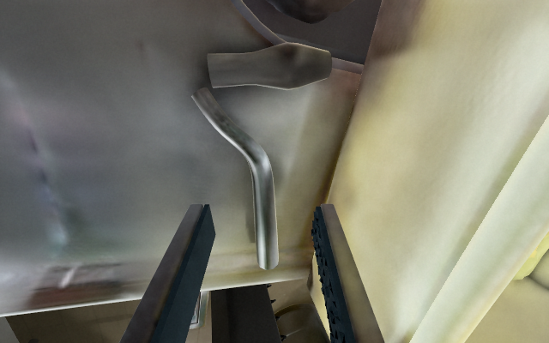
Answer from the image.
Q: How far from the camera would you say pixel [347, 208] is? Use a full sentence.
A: By my estimate, pixel [347, 208] is 13.3 centimetres from the camera.
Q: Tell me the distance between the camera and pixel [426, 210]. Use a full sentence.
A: Measured from the camera, pixel [426, 210] is 8.5 centimetres away.
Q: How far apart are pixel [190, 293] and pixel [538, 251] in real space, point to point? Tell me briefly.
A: Straight-line distance, pixel [190, 293] to pixel [538, 251]: 31.9 centimetres.
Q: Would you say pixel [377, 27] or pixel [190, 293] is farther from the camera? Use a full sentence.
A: Of pixel [377, 27] and pixel [190, 293], the one with the larger depth is pixel [377, 27].
